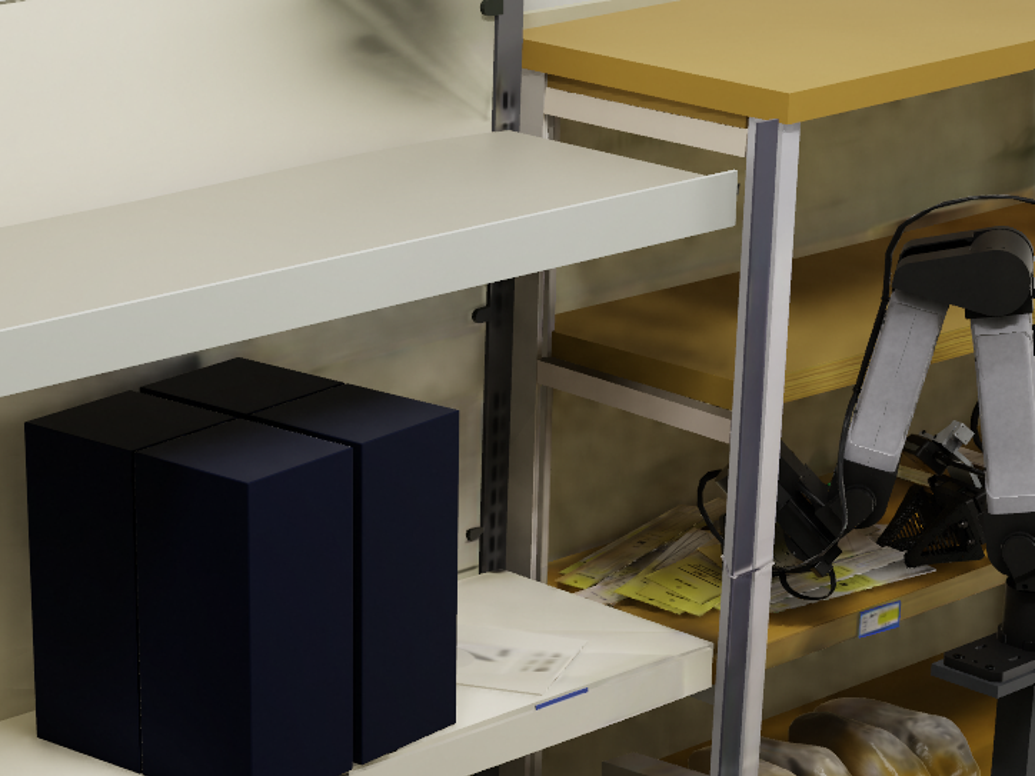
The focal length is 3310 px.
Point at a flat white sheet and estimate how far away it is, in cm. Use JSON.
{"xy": [512, 660], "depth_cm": 313.7}
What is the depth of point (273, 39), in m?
3.002
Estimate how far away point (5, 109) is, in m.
2.827
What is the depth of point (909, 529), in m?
3.566
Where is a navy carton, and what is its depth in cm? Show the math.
Position in the image: (252, 579)
Opposite edges: (139, 616), (353, 616)
Apparent size = 353 - 139 = 214 px
True size ≈ 18.3 cm
Depth = focal length * true size / apparent size = 3310 * 18.3 / 214 = 283.1 cm
